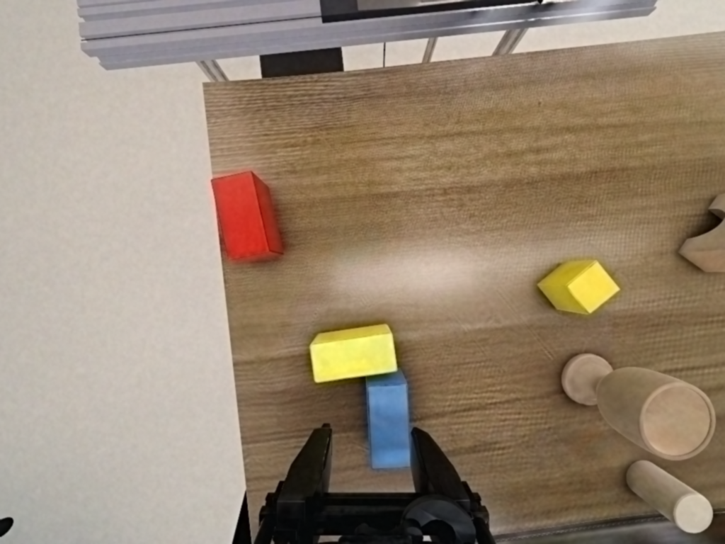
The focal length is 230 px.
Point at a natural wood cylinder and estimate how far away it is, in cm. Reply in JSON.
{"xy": [660, 486], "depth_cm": 17.8}
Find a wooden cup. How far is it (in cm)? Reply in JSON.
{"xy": [642, 409], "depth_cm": 14.0}
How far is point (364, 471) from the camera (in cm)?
19.6
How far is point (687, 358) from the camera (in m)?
0.199
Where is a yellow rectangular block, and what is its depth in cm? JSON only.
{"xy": [367, 343], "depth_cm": 16.8}
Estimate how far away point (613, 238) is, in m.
0.199
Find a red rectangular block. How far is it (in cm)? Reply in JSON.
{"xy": [256, 235], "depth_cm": 16.5}
